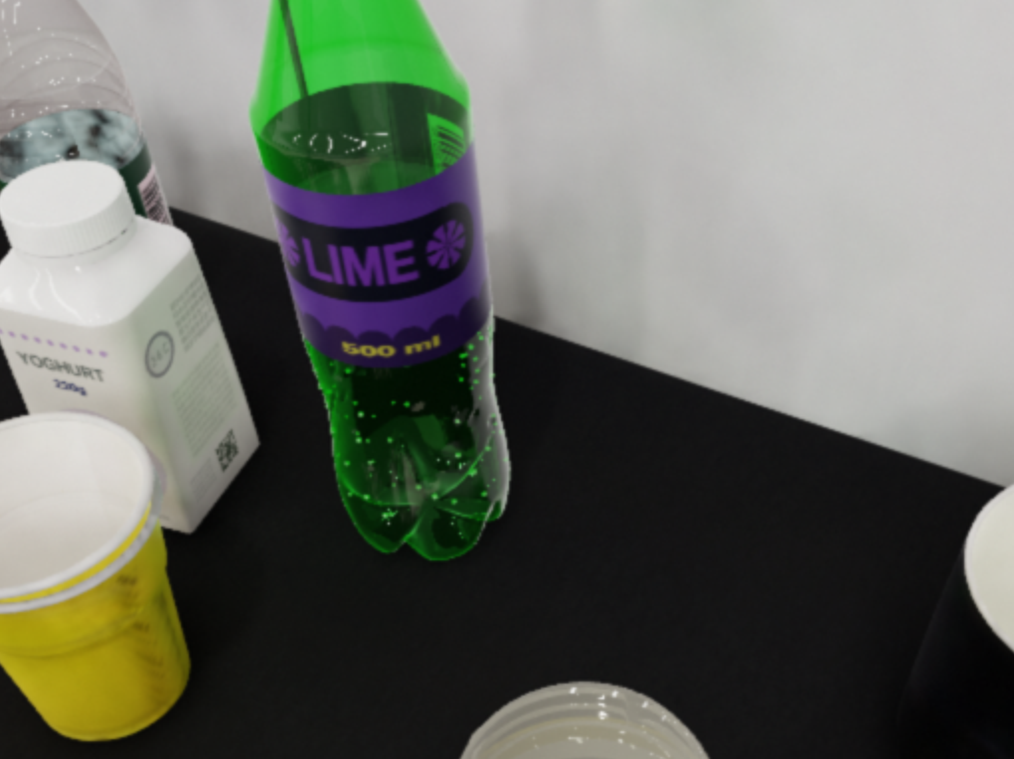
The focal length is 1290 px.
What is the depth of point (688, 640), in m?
0.442
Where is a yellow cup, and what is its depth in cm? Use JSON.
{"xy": [64, 648], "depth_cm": 37.3}
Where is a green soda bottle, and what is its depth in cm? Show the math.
Location: (408, 418)
Endpoints: (278, 240), (483, 219)
Size in the image = √((483 − 278)² + (240 − 219)²) = 206 px
True size ≈ 5.9 cm
Distance = focal length × true size / size in the image = 1290 × 5.9 / 206 = 36.9 cm
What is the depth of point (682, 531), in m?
0.477
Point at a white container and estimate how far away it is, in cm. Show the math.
Location: (76, 322)
Endpoints: (44, 165), (191, 532)
Size in the image = √((191 − 44)² + (532 − 165)²) = 395 px
True size ≈ 13.5 cm
Distance = focal length × true size / size in the image = 1290 × 13.5 / 395 = 44.1 cm
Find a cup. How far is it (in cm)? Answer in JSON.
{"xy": [58, 527], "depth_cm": 40.0}
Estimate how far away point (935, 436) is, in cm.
49.4
